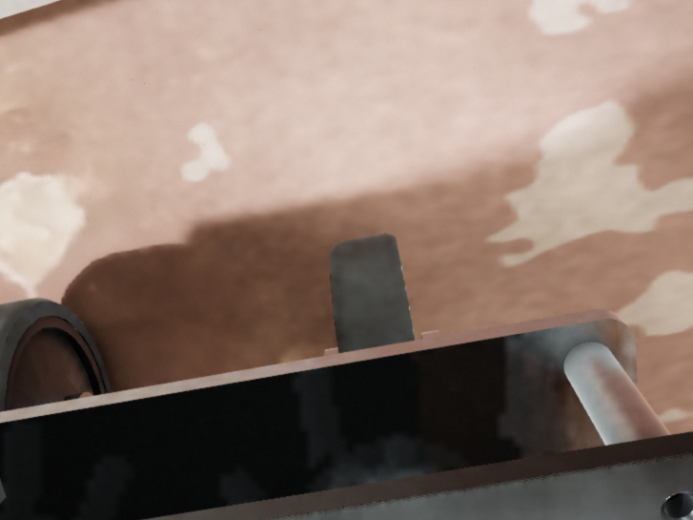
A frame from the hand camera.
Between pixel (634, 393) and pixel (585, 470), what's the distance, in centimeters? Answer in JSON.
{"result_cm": 6}
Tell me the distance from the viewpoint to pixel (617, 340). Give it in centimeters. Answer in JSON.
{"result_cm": 30}
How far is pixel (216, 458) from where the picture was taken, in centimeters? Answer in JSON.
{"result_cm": 32}
